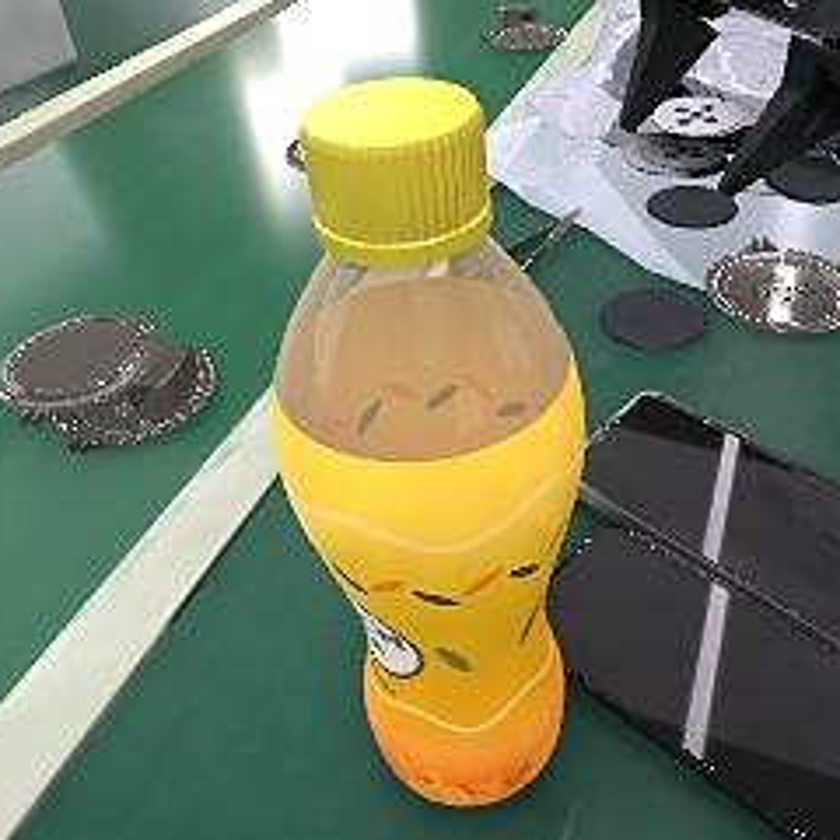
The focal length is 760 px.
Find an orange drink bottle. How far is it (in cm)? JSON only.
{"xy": [456, 404], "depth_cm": 13.6}
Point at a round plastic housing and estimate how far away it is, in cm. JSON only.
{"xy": [792, 292], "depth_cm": 45.8}
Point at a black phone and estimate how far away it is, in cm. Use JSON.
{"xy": [831, 568], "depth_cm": 30.6}
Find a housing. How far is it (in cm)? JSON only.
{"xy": [106, 418], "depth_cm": 42.7}
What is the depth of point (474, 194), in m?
0.128
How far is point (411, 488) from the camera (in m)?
0.141
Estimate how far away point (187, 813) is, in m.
0.261
